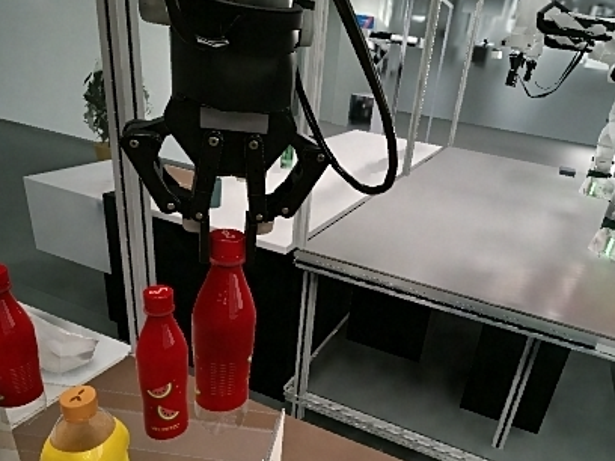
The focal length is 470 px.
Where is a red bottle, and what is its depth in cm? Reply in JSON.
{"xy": [223, 249], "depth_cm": 35.4}
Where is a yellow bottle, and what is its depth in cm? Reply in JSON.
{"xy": [95, 449], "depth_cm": 41.5}
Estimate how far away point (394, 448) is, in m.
1.783
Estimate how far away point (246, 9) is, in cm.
24.2
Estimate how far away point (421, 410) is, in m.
1.796
